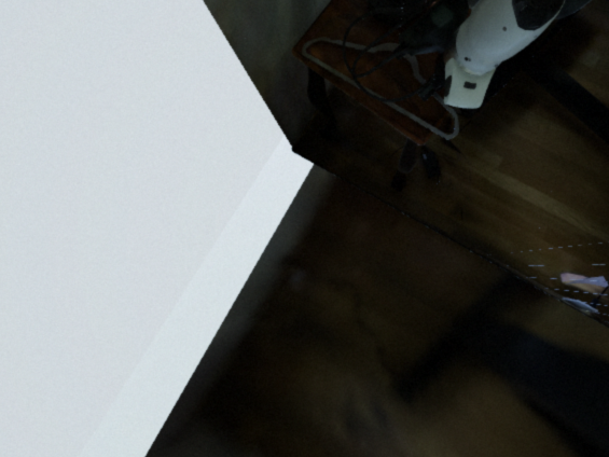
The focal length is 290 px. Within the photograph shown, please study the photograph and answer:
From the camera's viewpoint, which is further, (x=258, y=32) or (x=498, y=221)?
(x=498, y=221)

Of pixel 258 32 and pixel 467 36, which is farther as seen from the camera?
pixel 258 32

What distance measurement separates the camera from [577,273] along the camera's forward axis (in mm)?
971

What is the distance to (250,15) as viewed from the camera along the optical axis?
2.358 feet

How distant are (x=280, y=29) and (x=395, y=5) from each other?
303 millimetres

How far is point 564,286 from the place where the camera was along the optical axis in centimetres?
97.6

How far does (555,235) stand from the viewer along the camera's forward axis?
100.6 centimetres

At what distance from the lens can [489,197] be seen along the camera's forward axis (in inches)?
42.53

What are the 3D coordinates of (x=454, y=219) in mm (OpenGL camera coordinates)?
(617, 38, -1100)

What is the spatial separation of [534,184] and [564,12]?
873mm

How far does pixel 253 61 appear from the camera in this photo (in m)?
0.806

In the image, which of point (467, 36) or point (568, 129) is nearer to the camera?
point (467, 36)

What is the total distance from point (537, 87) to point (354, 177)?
33.05 inches

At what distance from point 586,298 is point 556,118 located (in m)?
0.726

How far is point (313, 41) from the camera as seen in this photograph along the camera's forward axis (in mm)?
759

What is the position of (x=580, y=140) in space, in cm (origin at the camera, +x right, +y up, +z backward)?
(111.8, 35.6, -103.1)

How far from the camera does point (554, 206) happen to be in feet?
3.350
